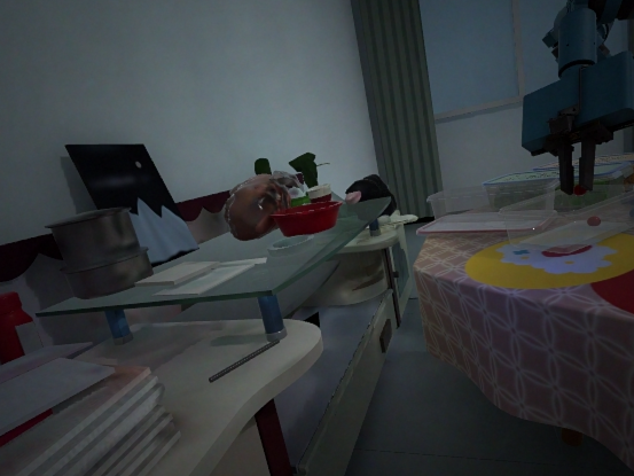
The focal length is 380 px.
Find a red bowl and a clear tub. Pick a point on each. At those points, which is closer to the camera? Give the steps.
Red bowl: at (295, 218), depth ≈ 84.4 cm
Clear tub: at (584, 219), depth ≈ 45.8 cm
Depths: 45.8 < 84.4
Closer to the camera: clear tub
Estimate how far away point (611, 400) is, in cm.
32.6
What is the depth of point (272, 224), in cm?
92.0
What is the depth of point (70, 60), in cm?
84.5
